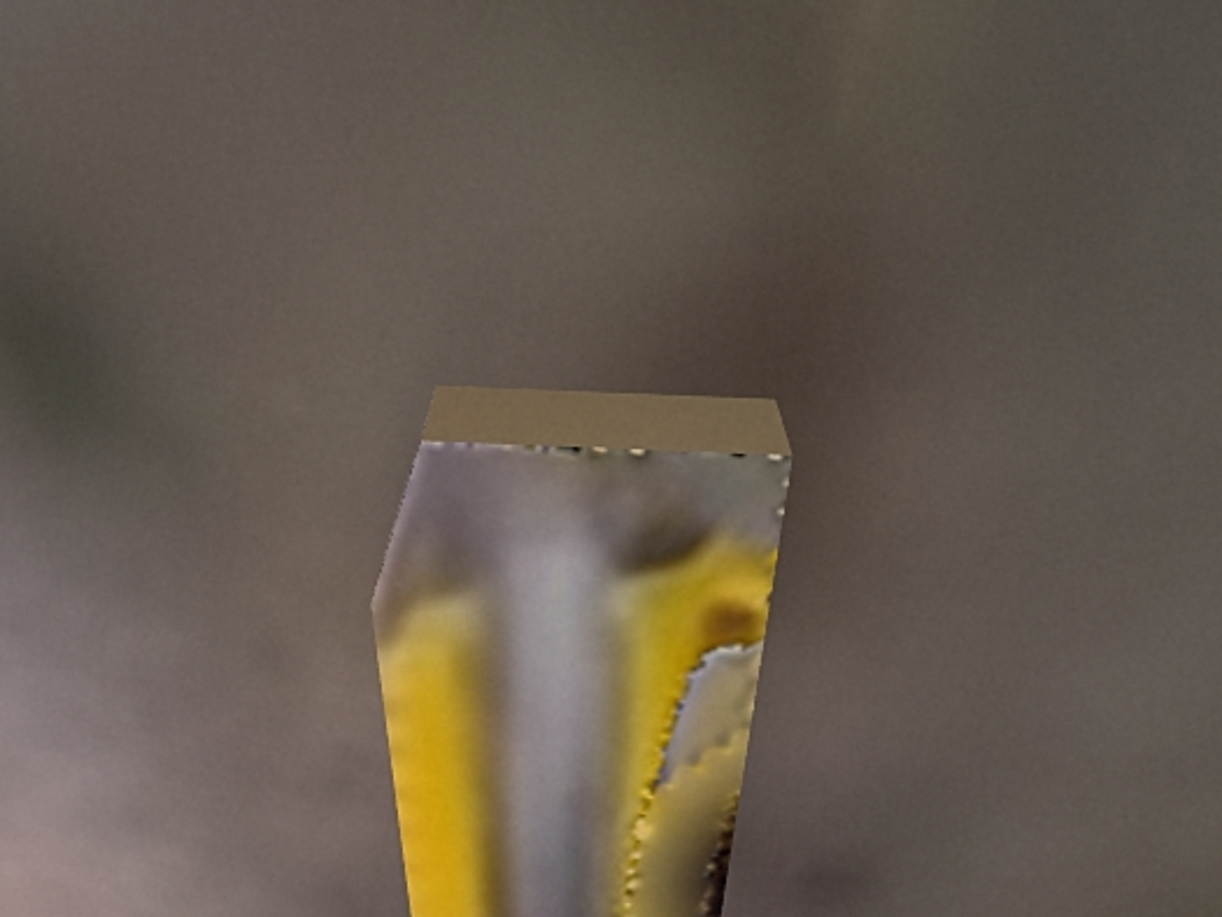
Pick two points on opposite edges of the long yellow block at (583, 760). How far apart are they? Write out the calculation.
Real size ≈ 3.7 cm
Endpoints: (386, 730), (742, 785)
Size in the image = sqrt((742 - 386)^2 + (785 - 730)^2) = 360 px
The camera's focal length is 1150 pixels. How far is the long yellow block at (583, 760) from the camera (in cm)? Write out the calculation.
Distance = focal length * real size / size in the image = 1150 * 3.7 / 360 = 11.8 cm
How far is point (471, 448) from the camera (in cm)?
9.9
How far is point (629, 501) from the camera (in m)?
0.102
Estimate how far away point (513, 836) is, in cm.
12.3
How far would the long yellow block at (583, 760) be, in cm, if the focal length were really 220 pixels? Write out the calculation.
Distance = focal length * real size / size in the image = 220 * 3.7 / 360 = 2.3 cm
